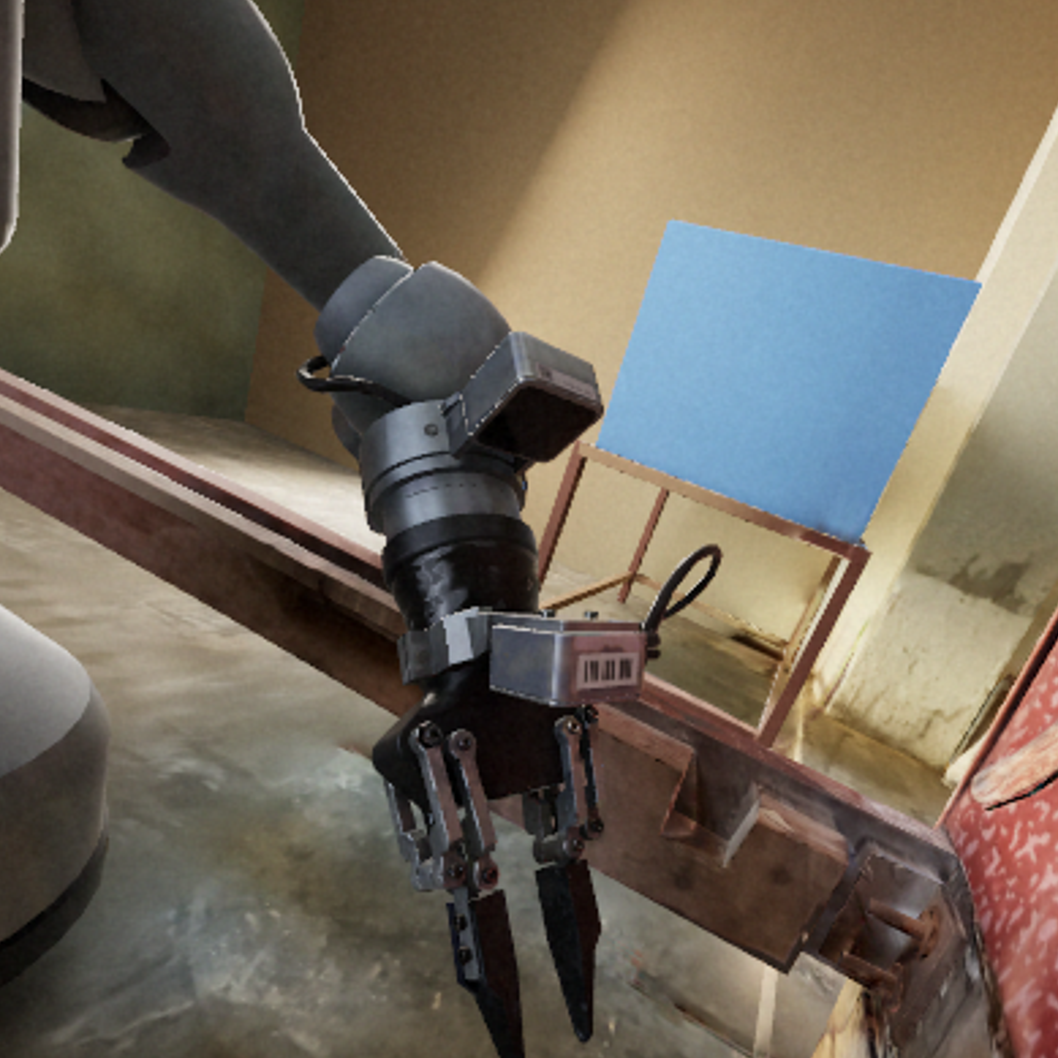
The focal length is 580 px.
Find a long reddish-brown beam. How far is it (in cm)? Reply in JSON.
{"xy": [276, 596], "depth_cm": 47.5}
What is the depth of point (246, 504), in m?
0.474
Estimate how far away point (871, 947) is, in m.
0.348
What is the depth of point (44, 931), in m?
0.476
